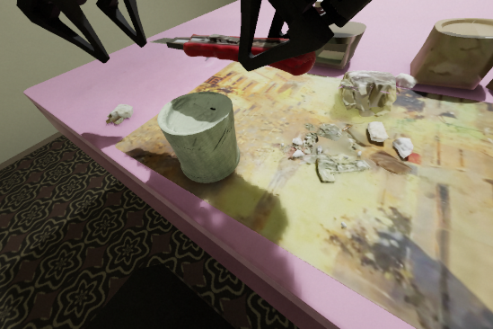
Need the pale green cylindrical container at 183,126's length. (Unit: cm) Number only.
10.9

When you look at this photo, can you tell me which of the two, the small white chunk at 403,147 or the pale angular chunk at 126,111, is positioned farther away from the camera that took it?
pale angular chunk

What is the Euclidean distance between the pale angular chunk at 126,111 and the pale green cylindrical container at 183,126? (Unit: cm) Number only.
21.5

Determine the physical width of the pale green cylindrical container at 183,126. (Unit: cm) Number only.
7.1

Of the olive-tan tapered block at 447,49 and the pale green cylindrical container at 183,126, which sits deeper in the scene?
olive-tan tapered block

